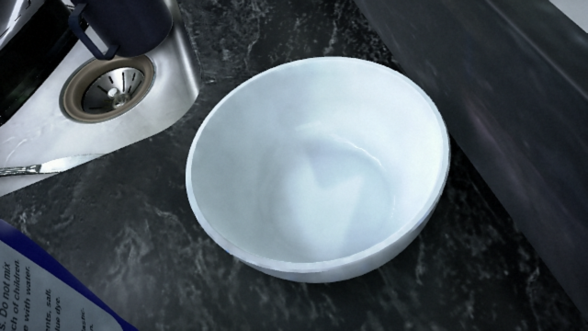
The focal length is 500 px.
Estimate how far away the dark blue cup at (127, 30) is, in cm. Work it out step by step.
Real size ≈ 11.5 cm
Edges: (71, 30), (170, 30)
Apparent size = 170 - 71 = 99 px
Depth = focal length * real size / apparent size = 500 * 11.5 / 99 = 58.1 cm
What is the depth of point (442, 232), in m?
0.242
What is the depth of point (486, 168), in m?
0.244
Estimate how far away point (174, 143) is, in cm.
31.2
